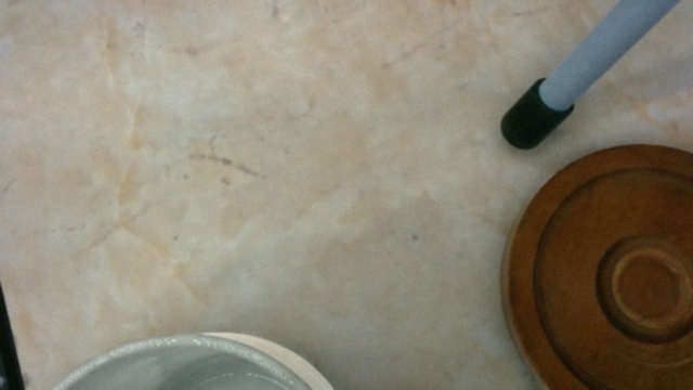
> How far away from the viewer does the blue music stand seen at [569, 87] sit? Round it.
21 centimeters or so.
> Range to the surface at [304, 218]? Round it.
Maybe 24 centimeters.
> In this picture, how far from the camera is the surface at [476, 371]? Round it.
Somewhere near 23 centimeters.
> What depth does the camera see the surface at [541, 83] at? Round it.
I'd say 22 centimeters.
